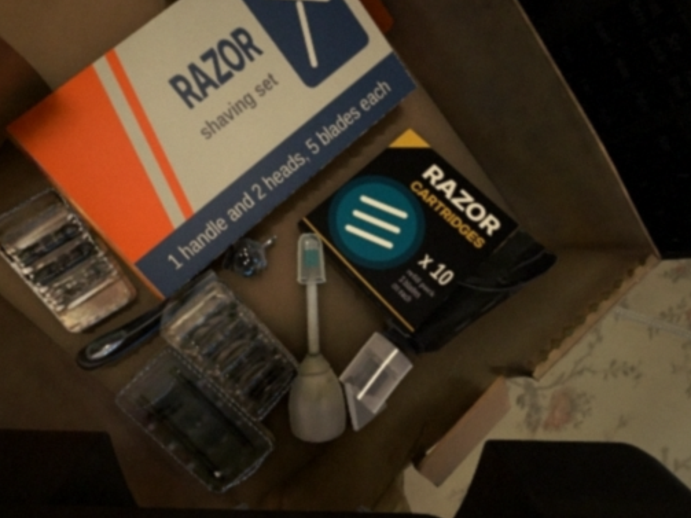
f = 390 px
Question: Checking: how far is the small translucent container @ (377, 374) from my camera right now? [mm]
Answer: 235 mm

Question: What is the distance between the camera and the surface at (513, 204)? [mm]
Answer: 282 mm

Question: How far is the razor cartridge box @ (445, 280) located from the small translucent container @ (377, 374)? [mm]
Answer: 69 mm

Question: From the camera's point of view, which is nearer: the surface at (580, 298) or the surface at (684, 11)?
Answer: the surface at (684, 11)

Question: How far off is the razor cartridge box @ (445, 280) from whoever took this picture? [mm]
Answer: 235 mm

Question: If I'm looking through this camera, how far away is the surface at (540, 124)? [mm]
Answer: 221 mm

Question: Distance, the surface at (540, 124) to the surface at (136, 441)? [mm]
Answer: 278 mm

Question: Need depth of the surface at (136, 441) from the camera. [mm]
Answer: 203 mm

